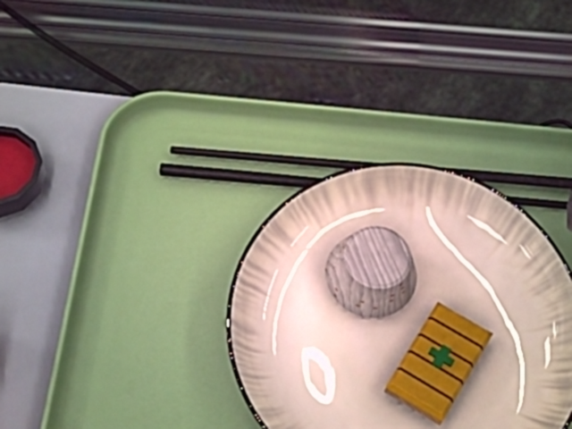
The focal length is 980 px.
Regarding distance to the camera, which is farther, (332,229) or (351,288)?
(332,229)

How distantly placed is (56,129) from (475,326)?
10.40 inches

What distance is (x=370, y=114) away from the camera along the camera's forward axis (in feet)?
1.859

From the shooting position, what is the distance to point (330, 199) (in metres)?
0.527

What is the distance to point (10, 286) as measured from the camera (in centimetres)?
52.2

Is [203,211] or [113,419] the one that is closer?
[113,419]

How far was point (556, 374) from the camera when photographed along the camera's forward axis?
19.32 inches

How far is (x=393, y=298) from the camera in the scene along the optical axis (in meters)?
0.501

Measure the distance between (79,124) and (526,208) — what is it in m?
0.263

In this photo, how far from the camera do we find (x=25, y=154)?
54.3cm

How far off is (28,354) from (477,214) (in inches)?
9.82

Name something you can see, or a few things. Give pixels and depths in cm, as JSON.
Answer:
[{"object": "yellow striped block", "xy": [445, 370], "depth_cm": 48.3}, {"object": "grey tapered cylinder", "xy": [365, 285], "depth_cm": 49.1}, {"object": "black chopstick", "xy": [241, 155], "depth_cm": 55.5}]

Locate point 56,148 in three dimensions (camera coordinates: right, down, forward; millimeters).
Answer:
(-132, -38, 563)

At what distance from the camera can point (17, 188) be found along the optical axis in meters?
0.533

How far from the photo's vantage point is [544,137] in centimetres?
57.0

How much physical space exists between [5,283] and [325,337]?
174 millimetres

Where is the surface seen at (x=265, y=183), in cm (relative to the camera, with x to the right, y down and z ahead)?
(-1.1, -1.7, 54.9)

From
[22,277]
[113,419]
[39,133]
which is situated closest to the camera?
[113,419]
